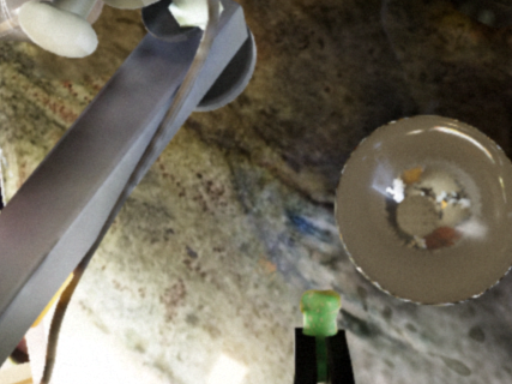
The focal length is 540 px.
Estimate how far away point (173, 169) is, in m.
0.43
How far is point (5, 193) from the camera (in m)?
0.44
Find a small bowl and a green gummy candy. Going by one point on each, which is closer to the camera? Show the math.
Small bowl: at (415, 235), depth ~ 40.0 cm
Green gummy candy: at (319, 306), depth ~ 17.4 cm
Depths: 17.4 < 40.0
Closer to the camera: green gummy candy
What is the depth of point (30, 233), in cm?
14.1
